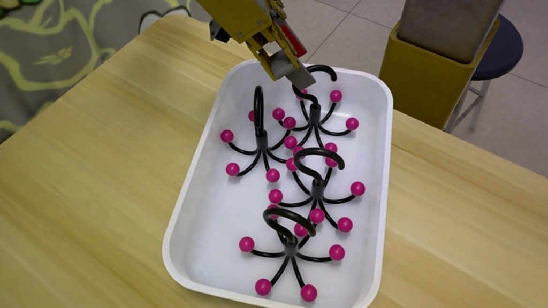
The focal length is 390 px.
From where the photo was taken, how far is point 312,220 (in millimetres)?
490

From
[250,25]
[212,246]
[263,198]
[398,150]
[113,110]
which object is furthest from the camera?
[113,110]

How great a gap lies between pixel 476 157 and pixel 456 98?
11.7 cm

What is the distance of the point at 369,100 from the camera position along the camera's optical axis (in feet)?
1.966

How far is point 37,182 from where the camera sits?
0.589 m

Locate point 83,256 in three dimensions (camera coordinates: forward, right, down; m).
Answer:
(0.522, -0.254, 0.138)

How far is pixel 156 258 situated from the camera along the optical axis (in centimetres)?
51.7

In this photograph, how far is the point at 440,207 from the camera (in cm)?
54.1

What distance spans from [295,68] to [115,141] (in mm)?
353

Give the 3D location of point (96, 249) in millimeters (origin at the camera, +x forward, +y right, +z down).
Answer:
(527, -240, 130)

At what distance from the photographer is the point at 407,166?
57.8cm

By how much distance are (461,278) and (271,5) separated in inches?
15.83

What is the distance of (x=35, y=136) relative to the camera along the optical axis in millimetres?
637

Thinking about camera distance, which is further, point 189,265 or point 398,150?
point 398,150

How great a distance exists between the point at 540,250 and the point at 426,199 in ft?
0.493

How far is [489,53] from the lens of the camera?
1.079 m

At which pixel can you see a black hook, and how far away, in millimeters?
[259, 126], 482 millimeters

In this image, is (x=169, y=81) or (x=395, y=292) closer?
(x=395, y=292)
